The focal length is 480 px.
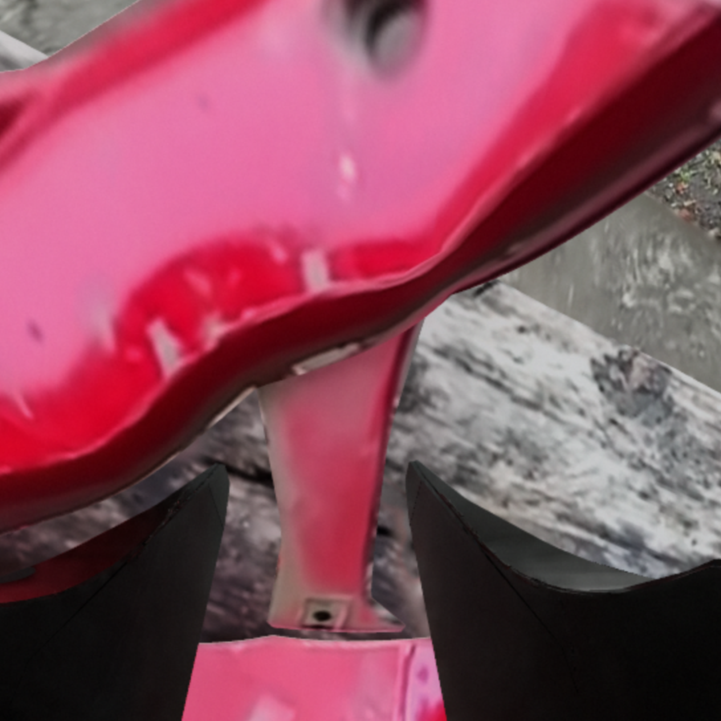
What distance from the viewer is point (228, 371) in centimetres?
12.2

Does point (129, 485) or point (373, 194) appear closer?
point (373, 194)

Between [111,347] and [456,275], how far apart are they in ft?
0.265

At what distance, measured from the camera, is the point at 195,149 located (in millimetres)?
100

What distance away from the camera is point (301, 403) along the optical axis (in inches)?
5.18

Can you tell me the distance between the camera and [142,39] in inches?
3.82

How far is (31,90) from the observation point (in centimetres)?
10.8

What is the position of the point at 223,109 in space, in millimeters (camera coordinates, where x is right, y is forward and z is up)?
(-28, 96, 50)

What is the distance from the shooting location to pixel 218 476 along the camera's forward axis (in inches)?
5.23

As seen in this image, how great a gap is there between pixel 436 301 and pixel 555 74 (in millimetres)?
51

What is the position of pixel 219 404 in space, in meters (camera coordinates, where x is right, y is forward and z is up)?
(-0.037, 0.126, -0.012)

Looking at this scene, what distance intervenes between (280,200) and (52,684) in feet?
0.279

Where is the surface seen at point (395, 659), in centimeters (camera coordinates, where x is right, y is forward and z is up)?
(1.2, 17.0, -10.4)

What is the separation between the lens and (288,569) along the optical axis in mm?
152

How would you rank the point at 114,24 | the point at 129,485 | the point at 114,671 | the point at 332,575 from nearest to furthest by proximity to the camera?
1. the point at 114,671
2. the point at 114,24
3. the point at 129,485
4. the point at 332,575

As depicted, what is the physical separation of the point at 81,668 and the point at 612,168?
127 millimetres

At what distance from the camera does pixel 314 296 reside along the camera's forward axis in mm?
108

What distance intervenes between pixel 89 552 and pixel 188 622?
0.134 feet

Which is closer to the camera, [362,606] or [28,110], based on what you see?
[28,110]

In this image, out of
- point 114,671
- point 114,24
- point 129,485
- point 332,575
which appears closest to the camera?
point 114,671

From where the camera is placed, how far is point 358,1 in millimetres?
85

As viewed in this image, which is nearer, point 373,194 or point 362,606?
point 373,194

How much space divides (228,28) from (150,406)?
8.3cm
